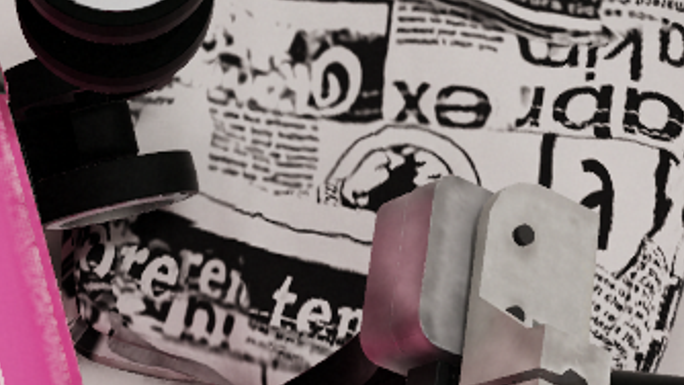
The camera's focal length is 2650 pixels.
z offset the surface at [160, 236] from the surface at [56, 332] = 20.4 cm
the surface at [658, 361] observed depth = 82.7 cm
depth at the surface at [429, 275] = 57.5 cm
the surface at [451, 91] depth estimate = 84.3 cm
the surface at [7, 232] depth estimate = 62.5 cm
